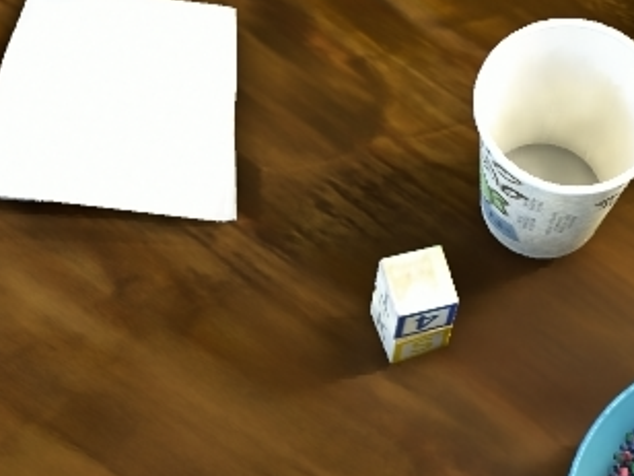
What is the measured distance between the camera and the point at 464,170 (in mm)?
1442

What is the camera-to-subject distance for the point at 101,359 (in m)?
1.40

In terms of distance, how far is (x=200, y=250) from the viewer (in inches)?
55.89

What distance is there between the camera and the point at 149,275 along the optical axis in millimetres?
1414

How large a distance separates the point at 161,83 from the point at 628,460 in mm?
300

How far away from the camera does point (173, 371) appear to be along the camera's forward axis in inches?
54.93

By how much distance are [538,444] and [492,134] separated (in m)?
0.15

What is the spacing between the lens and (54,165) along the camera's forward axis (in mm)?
1421

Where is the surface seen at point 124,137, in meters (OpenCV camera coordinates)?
(-0.094, -0.049, 1.431)

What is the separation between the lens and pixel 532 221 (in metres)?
1.37

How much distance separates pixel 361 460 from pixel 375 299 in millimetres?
76

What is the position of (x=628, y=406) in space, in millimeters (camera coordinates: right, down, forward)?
(142, 77, 1335)

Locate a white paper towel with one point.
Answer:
(147, 145)

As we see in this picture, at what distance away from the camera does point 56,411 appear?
4.544 feet

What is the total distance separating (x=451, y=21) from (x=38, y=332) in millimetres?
264
